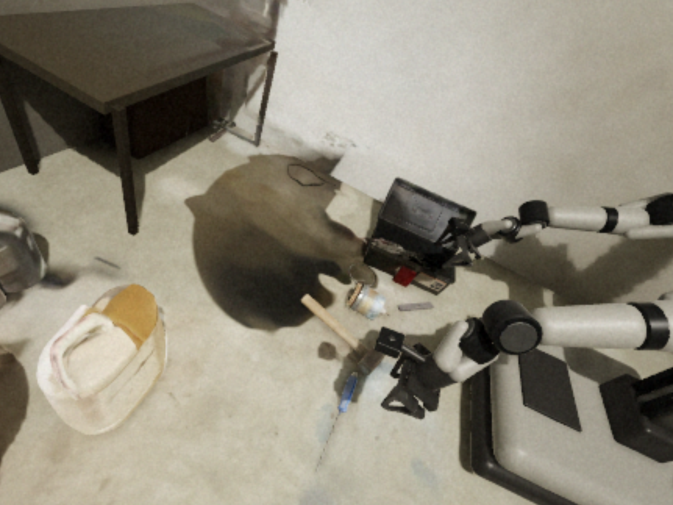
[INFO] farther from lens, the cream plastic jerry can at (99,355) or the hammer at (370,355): hammer
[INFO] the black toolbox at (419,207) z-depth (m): 1.371
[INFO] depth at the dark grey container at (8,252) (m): 0.697
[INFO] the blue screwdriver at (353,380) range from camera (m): 0.901
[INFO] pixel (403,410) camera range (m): 0.582
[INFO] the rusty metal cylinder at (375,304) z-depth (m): 1.040
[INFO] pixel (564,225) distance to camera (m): 0.881
